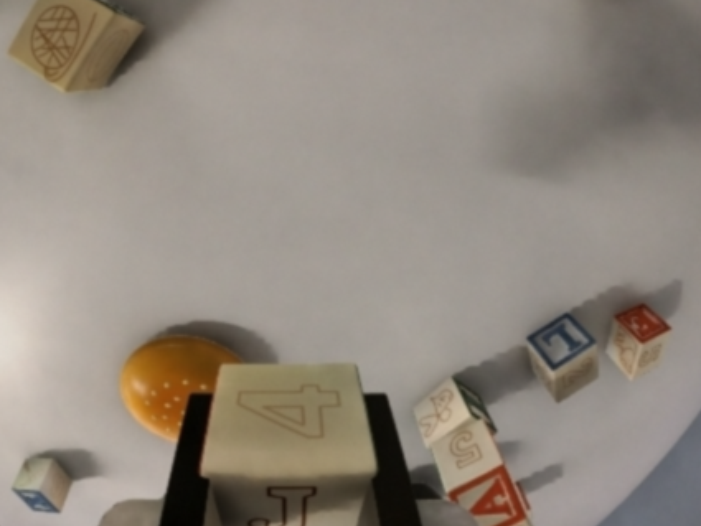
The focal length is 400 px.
[INFO] the cube at pixel 42,475 or pixel 256,385 in front: pixel 256,385
[INFO] pixel 416,169 or pixel 225,381 in front: pixel 225,381
[INFO] the alphabet block at pixel 291,467 or pixel 261,131 in front: alphabet block at pixel 291,467
